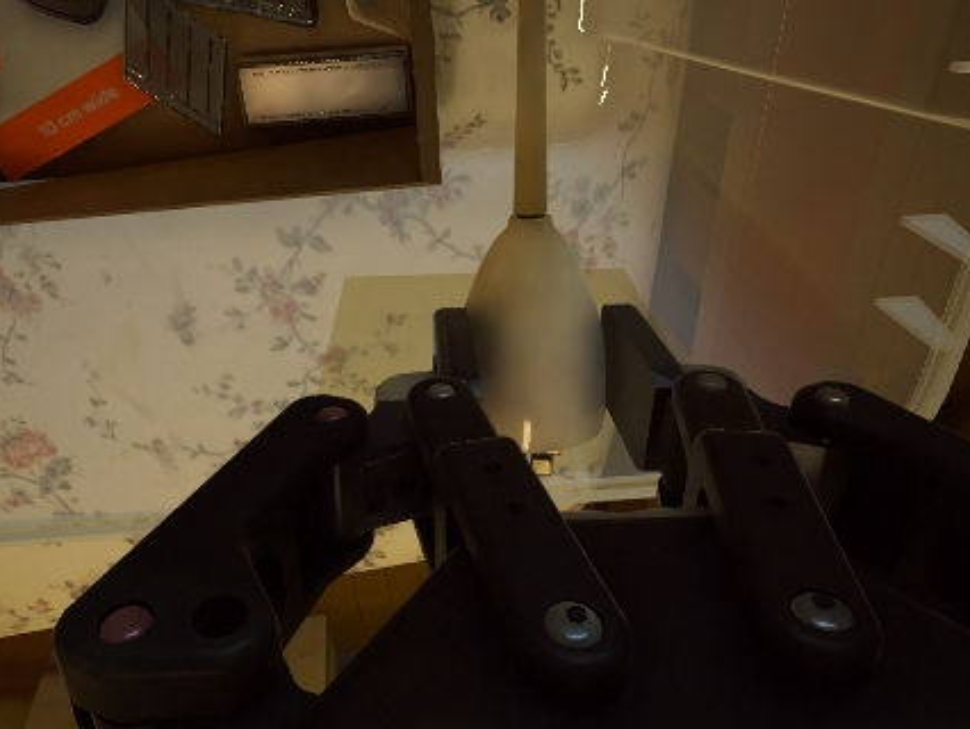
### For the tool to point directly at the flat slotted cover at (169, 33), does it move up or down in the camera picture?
up

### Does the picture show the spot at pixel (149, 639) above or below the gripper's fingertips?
below

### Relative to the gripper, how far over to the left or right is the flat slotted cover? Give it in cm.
left 13.9cm

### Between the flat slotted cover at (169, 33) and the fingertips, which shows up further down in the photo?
the fingertips

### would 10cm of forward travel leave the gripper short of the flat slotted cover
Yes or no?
yes

